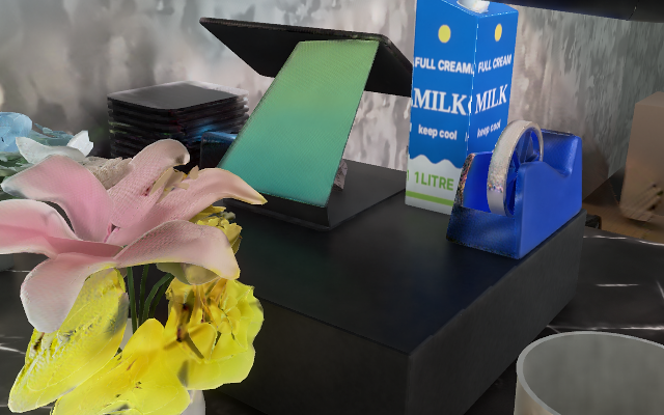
distance camera the blue tape dispenser at x=536, y=200
Report lengths in cm.
64.6 centimetres
How far back from the lens is the pink yellow bouquet at x=92, y=339? Report lengths in cm.
41.1 centimetres
From the camera, how far is the green tablet sign at x=312, y=103? Report lengths in cm.
72.8 centimetres
